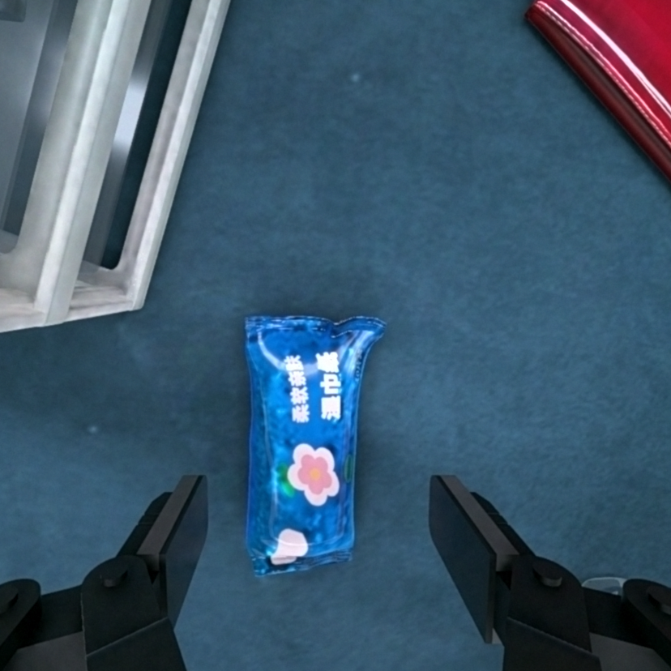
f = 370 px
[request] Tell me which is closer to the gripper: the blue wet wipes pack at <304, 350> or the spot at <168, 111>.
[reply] The blue wet wipes pack
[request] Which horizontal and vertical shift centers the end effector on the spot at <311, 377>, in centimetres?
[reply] Left: 0.1 centimetres, then up: 3.0 centimetres
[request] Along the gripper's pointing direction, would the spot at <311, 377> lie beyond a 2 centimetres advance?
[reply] Yes
